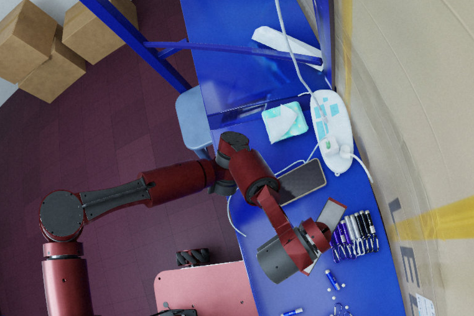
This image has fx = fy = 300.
Does the teal tissue pack measure wider than 15 cm across?
nope
From the camera, how far is the teal tissue pack? (Unit: cm)
78.5
